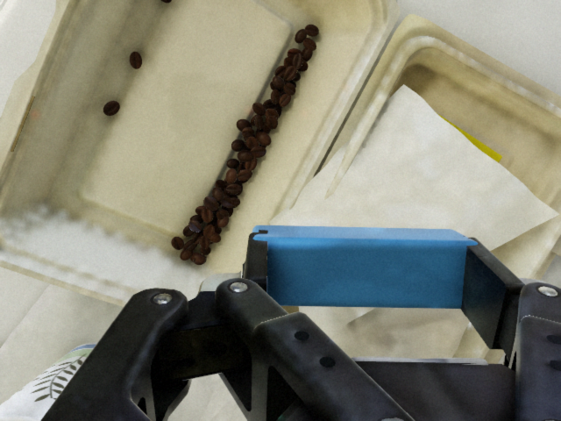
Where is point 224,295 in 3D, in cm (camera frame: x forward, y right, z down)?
(11.3, -1.4, 2.1)

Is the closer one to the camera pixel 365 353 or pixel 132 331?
pixel 132 331

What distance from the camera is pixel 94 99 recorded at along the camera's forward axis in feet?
0.910

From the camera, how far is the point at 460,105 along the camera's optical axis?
0.317 m

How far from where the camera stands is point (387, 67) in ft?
0.917

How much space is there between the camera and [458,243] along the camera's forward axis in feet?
0.499

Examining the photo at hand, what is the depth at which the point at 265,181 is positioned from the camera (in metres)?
0.304

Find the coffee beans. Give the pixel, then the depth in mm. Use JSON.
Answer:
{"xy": [244, 154], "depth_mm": 301}

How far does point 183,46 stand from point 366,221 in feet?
0.510

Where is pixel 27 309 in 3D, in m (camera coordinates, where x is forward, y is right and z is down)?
(0.328, -0.182, 0.071)

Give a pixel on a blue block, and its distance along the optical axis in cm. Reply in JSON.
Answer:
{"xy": [350, 254], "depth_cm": 15.1}

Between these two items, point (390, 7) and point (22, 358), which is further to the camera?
point (22, 358)

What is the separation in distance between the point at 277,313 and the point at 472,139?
23.9 centimetres

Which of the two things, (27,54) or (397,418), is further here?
(27,54)

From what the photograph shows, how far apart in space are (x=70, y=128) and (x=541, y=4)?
317mm

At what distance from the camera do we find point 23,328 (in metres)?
0.325

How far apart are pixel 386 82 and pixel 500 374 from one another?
21.4 centimetres

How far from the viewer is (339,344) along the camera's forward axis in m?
0.297

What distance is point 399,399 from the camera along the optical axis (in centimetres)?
8.5
